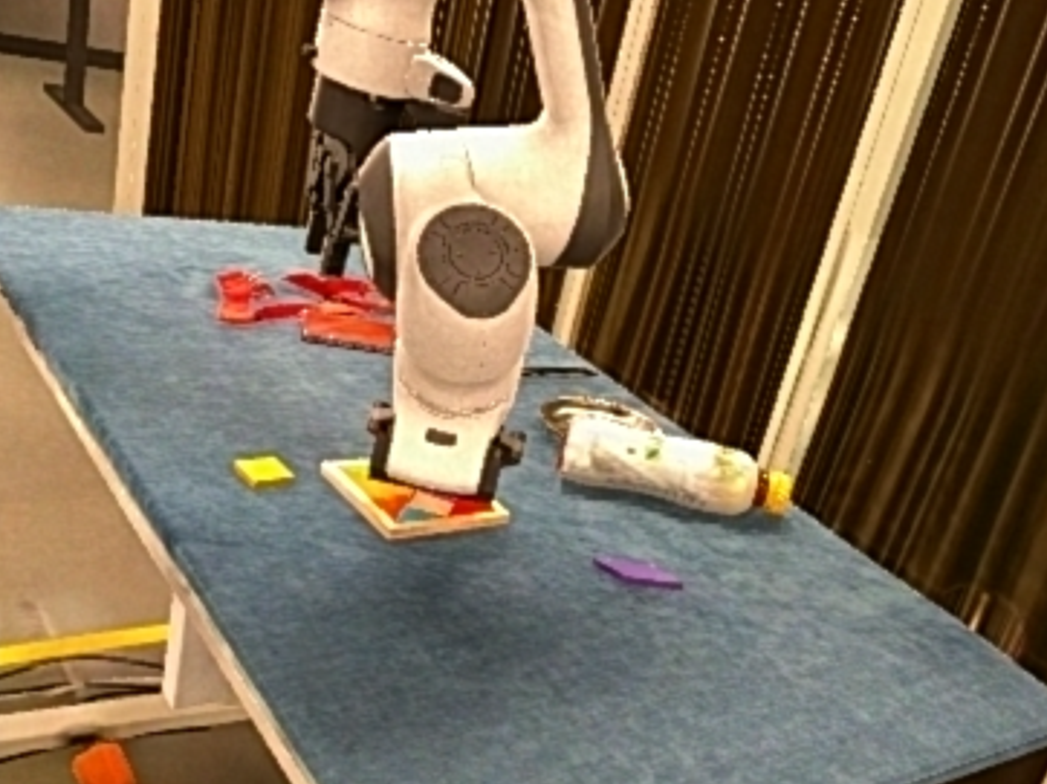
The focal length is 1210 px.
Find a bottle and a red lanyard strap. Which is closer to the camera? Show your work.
Bottle: at (655, 473), depth ≈ 111.6 cm
Red lanyard strap: at (235, 308), depth ≈ 130.7 cm
Compare the depths: 111.6 < 130.7
Answer: bottle
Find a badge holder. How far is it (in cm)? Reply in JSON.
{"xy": [339, 334], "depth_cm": 130.2}
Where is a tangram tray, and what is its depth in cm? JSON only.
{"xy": [461, 525], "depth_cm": 99.1}
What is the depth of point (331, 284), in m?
1.42
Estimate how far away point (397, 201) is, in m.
0.77
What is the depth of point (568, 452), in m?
1.10
